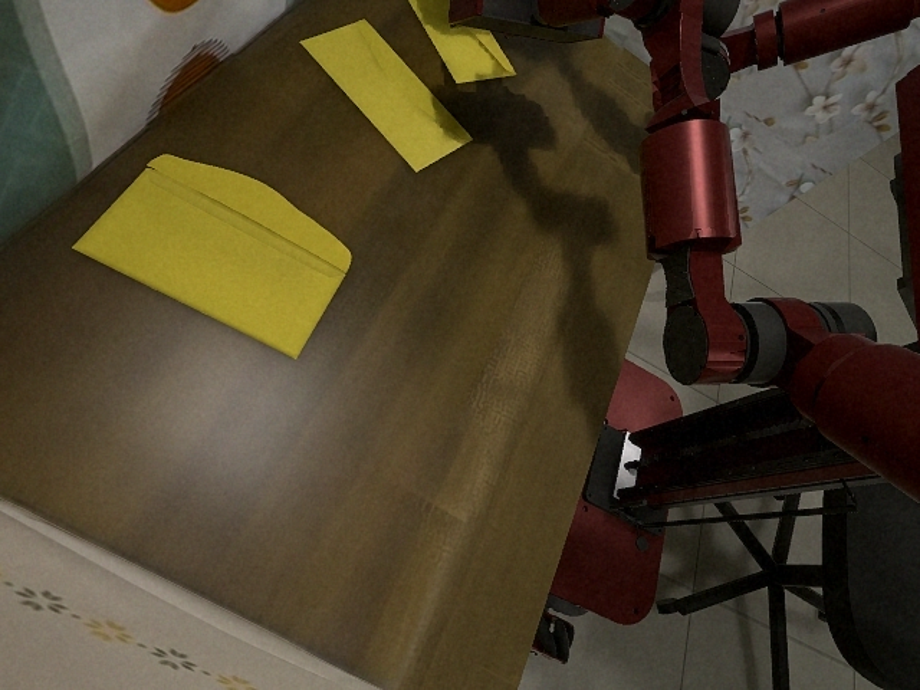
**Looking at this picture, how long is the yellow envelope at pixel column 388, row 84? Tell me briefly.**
The length of the yellow envelope at pixel column 388, row 84 is about 0.220 m.

